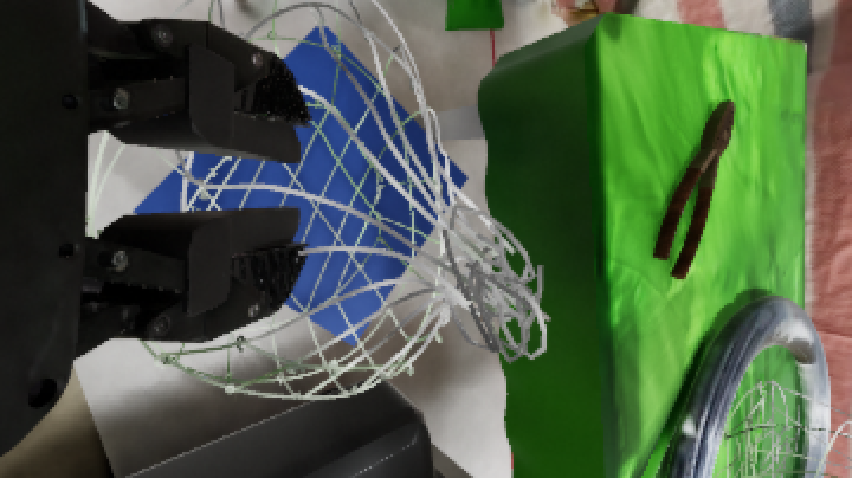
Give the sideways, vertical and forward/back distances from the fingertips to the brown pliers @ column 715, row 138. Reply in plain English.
Shift 12.2 inches right, 1.9 inches up and 8.9 inches forward.
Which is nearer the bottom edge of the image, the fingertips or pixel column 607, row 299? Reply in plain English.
Pixel column 607, row 299 is nearer the bottom of the image than the fingertips.
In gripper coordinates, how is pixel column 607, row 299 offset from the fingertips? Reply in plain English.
7.4 inches right, 3.5 inches down and 5.7 inches forward.
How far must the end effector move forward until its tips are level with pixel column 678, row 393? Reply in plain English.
Still 8.9 inches.
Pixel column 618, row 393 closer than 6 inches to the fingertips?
no
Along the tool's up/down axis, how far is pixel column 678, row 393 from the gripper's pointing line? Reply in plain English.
Offset is 8.0 inches down.
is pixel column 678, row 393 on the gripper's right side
yes
